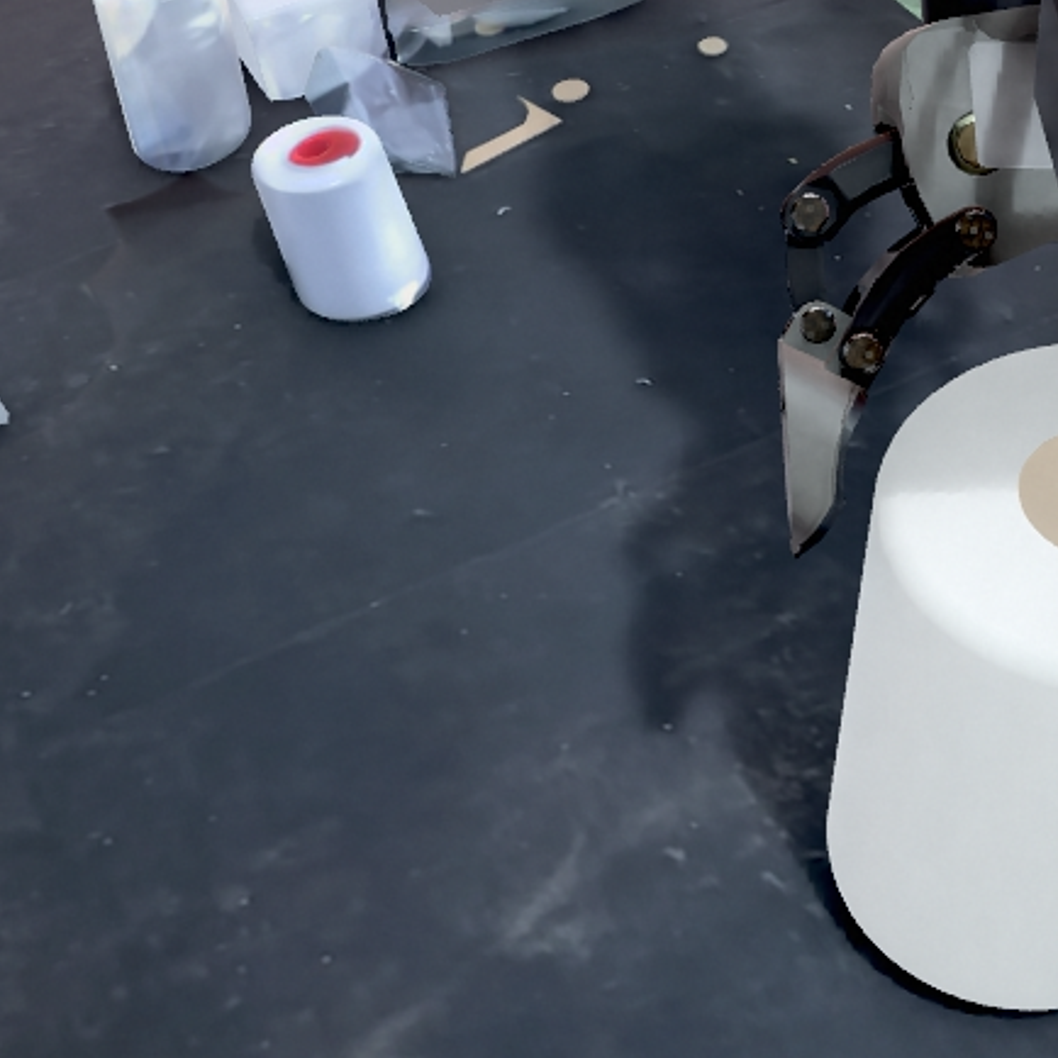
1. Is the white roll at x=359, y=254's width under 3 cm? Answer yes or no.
no
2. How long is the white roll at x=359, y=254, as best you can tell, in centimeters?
Somewhere around 8.7 cm.
